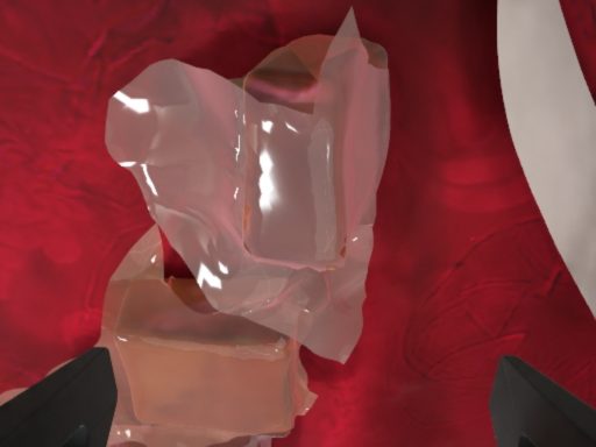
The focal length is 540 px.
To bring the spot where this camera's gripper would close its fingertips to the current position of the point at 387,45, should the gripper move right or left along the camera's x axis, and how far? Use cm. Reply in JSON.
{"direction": "right", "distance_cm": 3.1}

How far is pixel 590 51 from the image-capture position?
0.652 feet

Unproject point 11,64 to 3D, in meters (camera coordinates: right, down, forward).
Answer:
(-0.106, -0.059, 0.198)

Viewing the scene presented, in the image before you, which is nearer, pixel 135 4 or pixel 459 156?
pixel 135 4

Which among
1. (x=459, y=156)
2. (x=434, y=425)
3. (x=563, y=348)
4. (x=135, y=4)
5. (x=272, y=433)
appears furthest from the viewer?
(x=434, y=425)

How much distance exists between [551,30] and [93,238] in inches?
7.83

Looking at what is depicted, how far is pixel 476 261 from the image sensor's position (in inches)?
9.56

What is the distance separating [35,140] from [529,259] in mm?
217

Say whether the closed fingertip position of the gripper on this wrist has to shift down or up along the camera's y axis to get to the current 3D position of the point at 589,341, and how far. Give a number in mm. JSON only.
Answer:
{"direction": "down", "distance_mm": 29}

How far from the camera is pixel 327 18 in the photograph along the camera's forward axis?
18.5cm

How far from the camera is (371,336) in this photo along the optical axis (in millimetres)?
255

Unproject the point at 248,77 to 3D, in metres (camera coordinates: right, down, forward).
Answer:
(-0.013, -0.038, 0.140)

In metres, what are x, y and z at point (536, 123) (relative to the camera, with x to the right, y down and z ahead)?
(0.084, -0.035, 0.189)

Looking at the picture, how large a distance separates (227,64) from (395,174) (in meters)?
0.078

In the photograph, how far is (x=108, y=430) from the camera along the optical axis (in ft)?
0.351

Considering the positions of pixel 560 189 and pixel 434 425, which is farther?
pixel 434 425

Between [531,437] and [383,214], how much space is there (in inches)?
5.52

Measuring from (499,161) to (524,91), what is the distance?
4.1 cm

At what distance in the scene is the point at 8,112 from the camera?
8.15 inches

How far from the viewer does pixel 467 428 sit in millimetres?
302

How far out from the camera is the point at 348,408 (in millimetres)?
276

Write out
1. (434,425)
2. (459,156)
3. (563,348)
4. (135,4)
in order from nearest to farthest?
(135,4) → (459,156) → (563,348) → (434,425)

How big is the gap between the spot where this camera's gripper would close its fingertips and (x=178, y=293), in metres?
0.129

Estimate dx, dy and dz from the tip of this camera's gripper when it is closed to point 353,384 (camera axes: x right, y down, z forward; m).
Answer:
(0.027, 0.050, 0.161)

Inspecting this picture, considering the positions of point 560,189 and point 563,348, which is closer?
point 560,189

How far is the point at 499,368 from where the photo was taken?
0.105 metres

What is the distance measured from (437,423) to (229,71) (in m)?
0.219
